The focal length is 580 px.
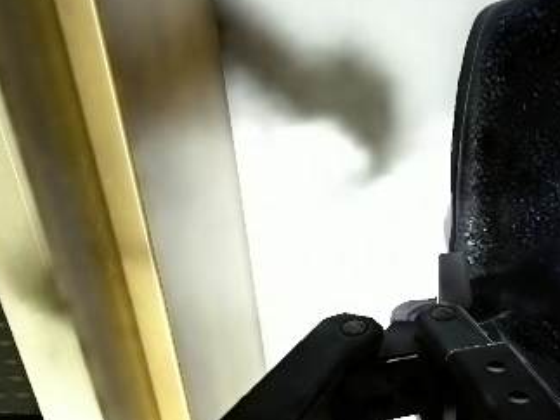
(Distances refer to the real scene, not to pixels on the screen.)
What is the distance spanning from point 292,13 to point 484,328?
8.17 inches

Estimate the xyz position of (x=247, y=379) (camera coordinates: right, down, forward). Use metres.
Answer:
(-0.017, 0.099, 0.342)

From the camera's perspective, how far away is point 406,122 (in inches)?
13.11

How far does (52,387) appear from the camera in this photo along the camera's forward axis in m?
0.199

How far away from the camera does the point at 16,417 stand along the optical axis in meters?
0.830

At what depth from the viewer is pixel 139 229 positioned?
0.220 metres

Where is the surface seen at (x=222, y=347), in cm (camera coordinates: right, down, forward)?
(-2.6, 6.9, 29.8)

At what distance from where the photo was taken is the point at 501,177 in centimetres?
25.7

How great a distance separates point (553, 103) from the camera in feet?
0.792

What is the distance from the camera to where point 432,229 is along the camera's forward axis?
0.350 metres

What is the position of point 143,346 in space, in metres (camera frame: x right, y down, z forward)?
(-0.049, 0.053, 0.236)

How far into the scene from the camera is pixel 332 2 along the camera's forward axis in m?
0.321

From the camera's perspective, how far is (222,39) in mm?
336
